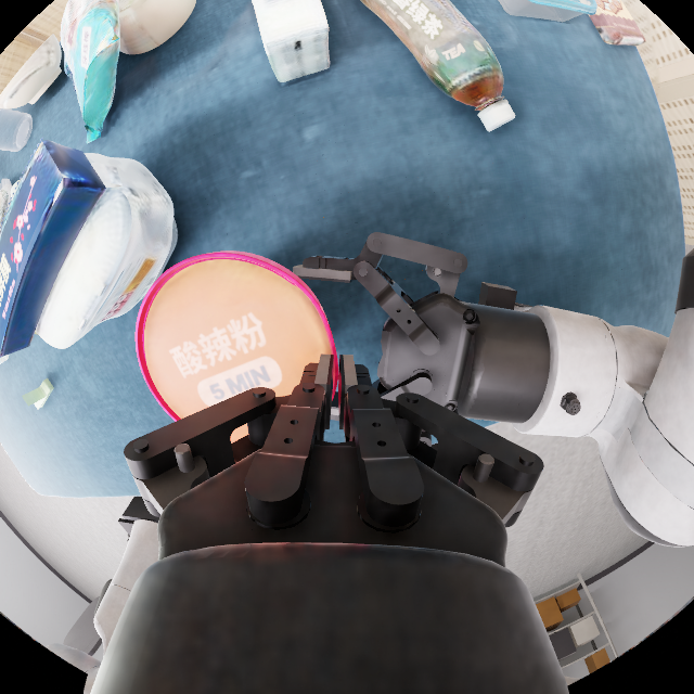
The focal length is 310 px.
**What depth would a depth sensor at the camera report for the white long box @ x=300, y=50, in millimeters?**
158

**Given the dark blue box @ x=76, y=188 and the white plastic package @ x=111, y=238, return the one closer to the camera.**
dark blue box

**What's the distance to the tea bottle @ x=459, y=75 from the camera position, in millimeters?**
168

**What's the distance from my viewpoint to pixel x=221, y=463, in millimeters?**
94

